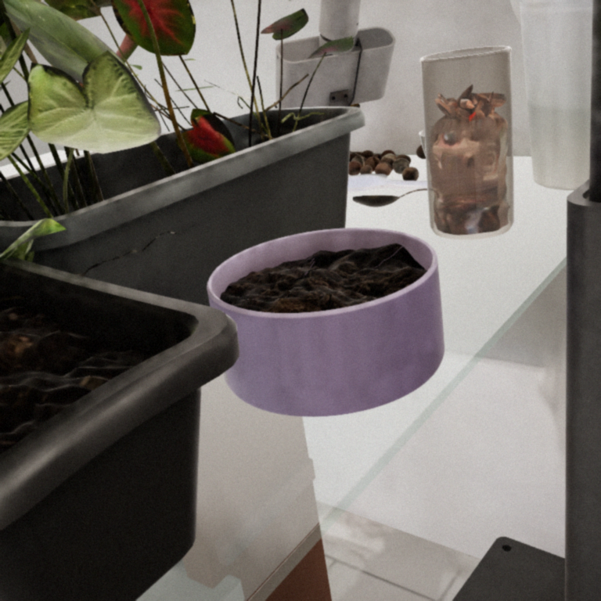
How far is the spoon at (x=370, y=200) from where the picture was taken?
About 869 mm
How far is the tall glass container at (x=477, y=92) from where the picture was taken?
About 642 mm
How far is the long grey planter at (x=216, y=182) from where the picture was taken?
About 567 mm
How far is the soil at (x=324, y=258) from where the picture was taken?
About 561 mm
